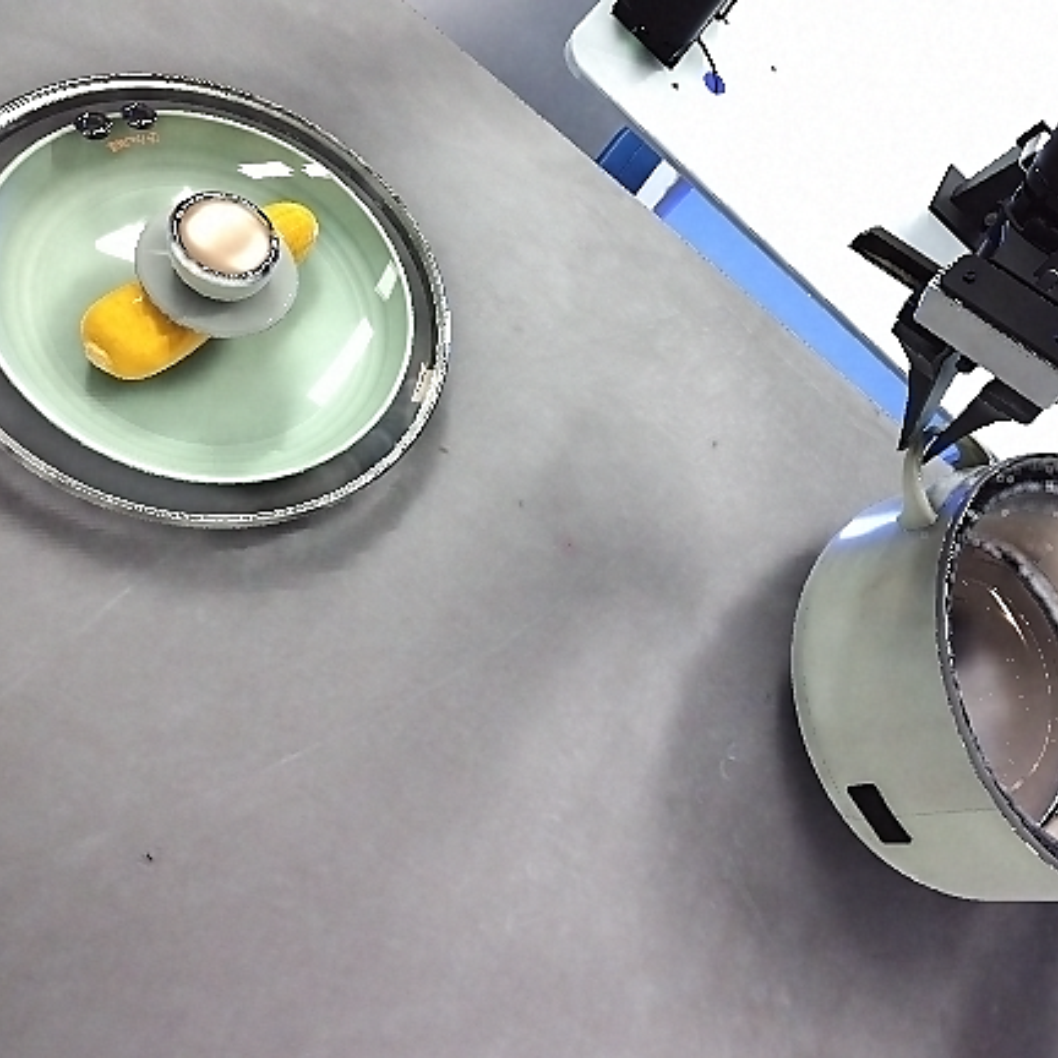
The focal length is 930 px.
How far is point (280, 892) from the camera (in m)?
0.416
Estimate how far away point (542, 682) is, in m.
0.503
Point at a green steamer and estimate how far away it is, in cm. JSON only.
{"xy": [975, 745], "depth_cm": 43.5}
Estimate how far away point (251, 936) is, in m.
0.406
